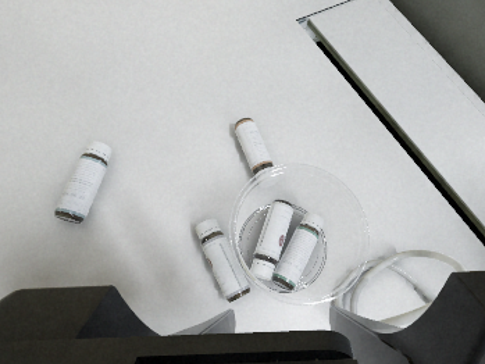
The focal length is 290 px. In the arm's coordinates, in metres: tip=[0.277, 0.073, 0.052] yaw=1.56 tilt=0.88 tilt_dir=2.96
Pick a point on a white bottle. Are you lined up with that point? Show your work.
White bottle: at (245, 127)
Going straight down, the gripper lands at: (253, 310)
Offset right in the picture: about -0.010 m
Offset up in the picture: about 0.188 m
Picture right, in the arm's axes = (cos(yaw), sin(yaw)) = (cos(1.56), sin(1.56)) = (0.011, 1.000)
Picture up, in the arm's axes = (-sin(yaw), cos(yaw)) = (-1.000, 0.011)
Move = offset right * picture right + offset up * picture up = -0.010 * (0.011, 1.000) + 0.188 * (-1.000, 0.011) = (-0.188, -0.008) m
New position = tip + move = (0.277, 0.073) + (-0.188, -0.008) = (0.089, 0.065) m
Length of the move = sqrt((-0.188)^2 + (-0.008)^2) = 0.188 m
Lined up (within 0.02 m)? 0.188 >= 0.02, so no
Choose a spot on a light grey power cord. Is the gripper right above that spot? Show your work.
Light grey power cord: at (353, 309)
Going straight down, the gripper lands at: (253, 310)
Offset right in the picture: about 0.094 m
Offset up in the picture: about -0.002 m
Picture right, in the arm's axes = (cos(yaw), sin(yaw)) = (cos(1.56), sin(1.56)) = (0.011, 1.000)
Picture up, in the arm's axes = (-sin(yaw), cos(yaw)) = (-1.000, 0.011)
Move = offset right * picture right + offset up * picture up = 0.094 * (0.011, 1.000) + (-0.002) * (-1.000, 0.011) = (0.003, 0.094) m
New position = tip + move = (0.277, 0.073) + (0.003, 0.094) = (0.280, 0.167) m
Length of the move = sqrt(0.003^2 + 0.094^2) = 0.094 m
Lined up (within 0.02 m)? 0.094 >= 0.02, so no
